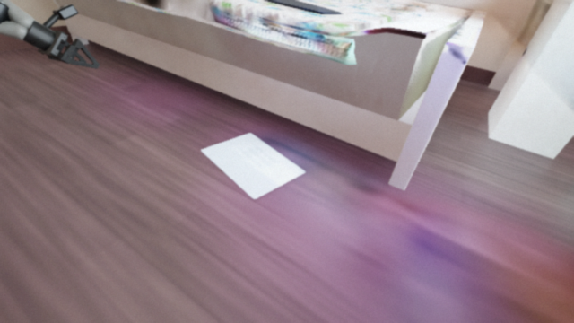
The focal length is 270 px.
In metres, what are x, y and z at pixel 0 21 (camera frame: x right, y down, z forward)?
(-0.652, -0.317, 0.617)

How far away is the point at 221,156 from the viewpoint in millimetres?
892

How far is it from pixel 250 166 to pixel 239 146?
0.119 metres

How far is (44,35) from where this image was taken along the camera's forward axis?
65.9 centimetres

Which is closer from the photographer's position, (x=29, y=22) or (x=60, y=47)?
(x=29, y=22)

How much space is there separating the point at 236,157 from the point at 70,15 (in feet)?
1.852

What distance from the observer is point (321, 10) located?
0.907 meters

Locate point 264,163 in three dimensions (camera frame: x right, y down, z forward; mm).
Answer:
(-75, 7, 885)

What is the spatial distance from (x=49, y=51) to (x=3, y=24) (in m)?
0.091

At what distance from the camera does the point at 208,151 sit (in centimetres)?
90.9

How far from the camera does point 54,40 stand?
0.674 meters

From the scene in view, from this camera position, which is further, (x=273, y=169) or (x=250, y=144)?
(x=250, y=144)

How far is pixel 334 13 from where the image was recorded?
0.896 meters

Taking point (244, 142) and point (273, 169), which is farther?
point (244, 142)

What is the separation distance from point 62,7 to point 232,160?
0.583m

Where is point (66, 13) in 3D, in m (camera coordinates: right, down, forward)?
(-0.556, -0.373, 0.686)

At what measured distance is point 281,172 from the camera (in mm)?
856

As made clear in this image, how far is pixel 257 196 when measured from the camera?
2.494 feet

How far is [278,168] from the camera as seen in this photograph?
2.864 ft

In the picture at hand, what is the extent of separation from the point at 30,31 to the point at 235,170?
59.1 cm

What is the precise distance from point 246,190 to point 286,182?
126 mm
